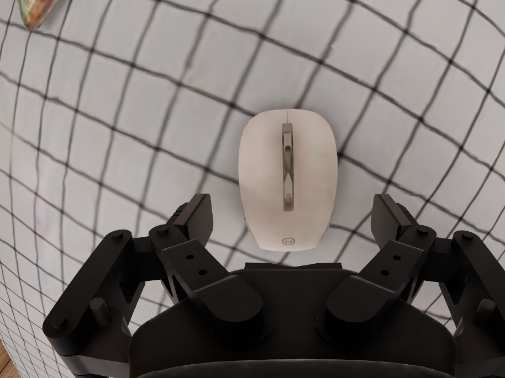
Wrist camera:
Jaw opening for the white mouse (millimeters)?
The physical width of the white mouse comes out to 58 millimeters.
Guess how far the white mouse is from the lens. (in millimeters)
The z-distance from the camera to the white mouse is 161 millimeters.
